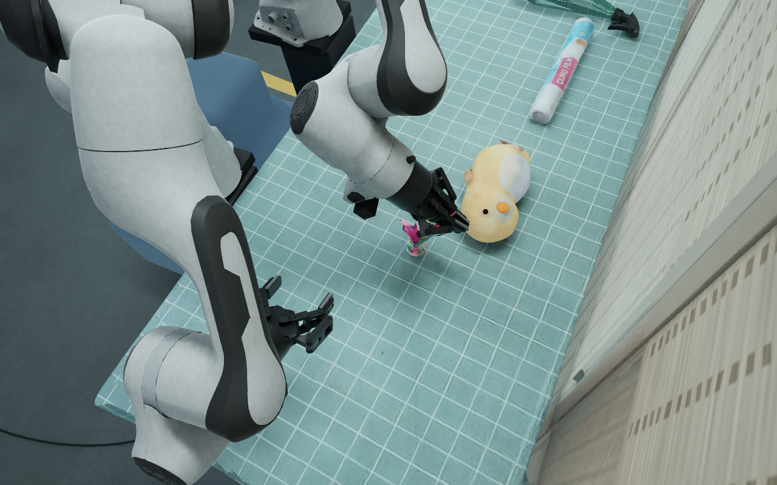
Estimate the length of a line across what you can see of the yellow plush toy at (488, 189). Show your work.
Physical size ≈ 10.5 cm
Edges: (465, 182), (519, 199)
Apparent size = √((519 - 465)² + (199 - 182)²) = 57 px
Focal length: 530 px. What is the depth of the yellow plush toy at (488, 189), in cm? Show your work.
Distance = focal length × physical size / apparent size = 530 × 10.5 / 57 = 97.6 cm
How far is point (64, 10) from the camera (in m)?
0.47
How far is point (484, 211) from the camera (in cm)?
94.4
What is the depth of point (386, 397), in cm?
89.4
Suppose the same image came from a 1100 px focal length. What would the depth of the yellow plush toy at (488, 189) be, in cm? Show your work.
Distance = focal length × physical size / apparent size = 1100 × 10.5 / 57 = 202.6 cm
